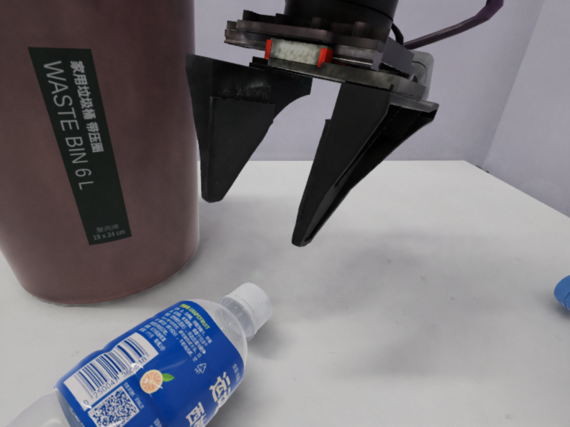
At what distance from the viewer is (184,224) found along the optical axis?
0.911 ft

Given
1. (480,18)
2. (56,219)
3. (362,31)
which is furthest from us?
(480,18)

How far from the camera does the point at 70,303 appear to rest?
0.815 feet

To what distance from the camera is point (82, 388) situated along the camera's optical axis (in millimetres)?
129

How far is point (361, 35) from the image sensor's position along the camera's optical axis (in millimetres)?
125

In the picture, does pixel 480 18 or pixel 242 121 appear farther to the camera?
pixel 480 18

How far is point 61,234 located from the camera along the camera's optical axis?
8.43 inches

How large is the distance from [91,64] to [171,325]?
0.484ft

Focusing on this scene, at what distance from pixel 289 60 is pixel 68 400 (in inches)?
6.58

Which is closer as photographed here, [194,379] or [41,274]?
[194,379]

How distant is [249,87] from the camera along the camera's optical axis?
18.5cm

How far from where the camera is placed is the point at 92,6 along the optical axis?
0.162m

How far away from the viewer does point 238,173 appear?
0.654 ft

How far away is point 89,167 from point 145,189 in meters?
0.039

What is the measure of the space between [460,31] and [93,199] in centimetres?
29.1

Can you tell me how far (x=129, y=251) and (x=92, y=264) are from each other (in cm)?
2.6

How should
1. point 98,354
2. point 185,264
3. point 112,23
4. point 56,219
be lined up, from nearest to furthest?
1. point 98,354
2. point 112,23
3. point 56,219
4. point 185,264

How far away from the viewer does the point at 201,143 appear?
6.92 inches

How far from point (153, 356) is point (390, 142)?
6.36 inches

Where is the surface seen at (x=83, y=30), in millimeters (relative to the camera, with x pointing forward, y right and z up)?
(165, -105, 96)

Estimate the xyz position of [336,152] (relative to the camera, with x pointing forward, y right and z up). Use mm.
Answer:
(131, 21, 25)

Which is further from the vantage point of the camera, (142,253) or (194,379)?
(142,253)

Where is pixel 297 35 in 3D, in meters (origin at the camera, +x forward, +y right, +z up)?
(0.130, 0.005, 0.073)
